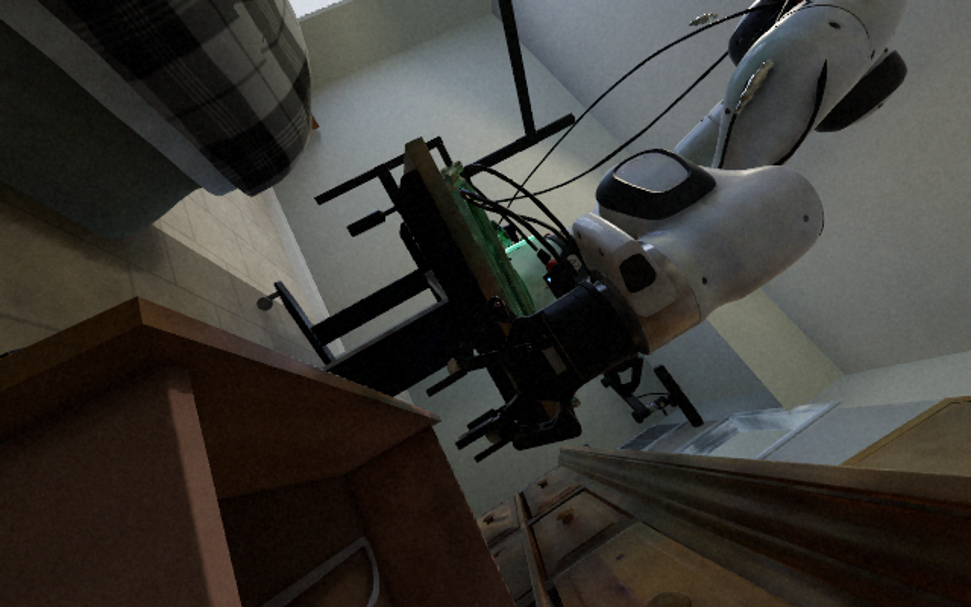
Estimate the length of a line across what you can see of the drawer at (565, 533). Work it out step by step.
Actual size ≈ 15.8 cm
Opposite edges: (540, 552), (606, 504)
Size in pixels = √((606 - 540)² + (552 - 504)²) = 82 px
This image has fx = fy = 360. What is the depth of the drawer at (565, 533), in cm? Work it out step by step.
Distance = focal length · actual size / size in pixels = 360 · 15.8 / 82 = 69.4 cm
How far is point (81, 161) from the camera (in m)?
0.80
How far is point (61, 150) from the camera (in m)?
0.77
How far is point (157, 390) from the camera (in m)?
0.12
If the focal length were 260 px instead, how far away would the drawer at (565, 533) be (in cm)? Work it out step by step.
Distance = focal length · actual size / size in pixels = 260 · 15.8 / 82 = 50.1 cm
